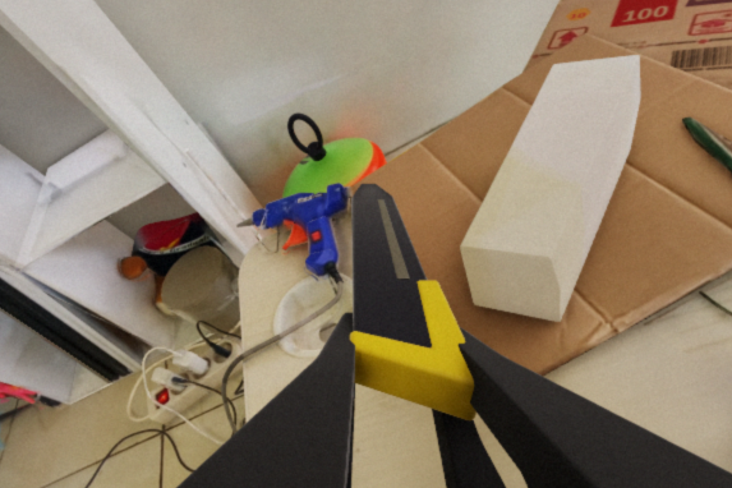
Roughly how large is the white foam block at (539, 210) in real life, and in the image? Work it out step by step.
Real size ≈ 16.6 cm
Opposite edges: (499, 310), (602, 58)
Apparent size = √((602 - 499)² + (310 - 58)²) = 272 px
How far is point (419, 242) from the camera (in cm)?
31.6
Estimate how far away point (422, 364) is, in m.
0.078
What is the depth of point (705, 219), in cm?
23.7
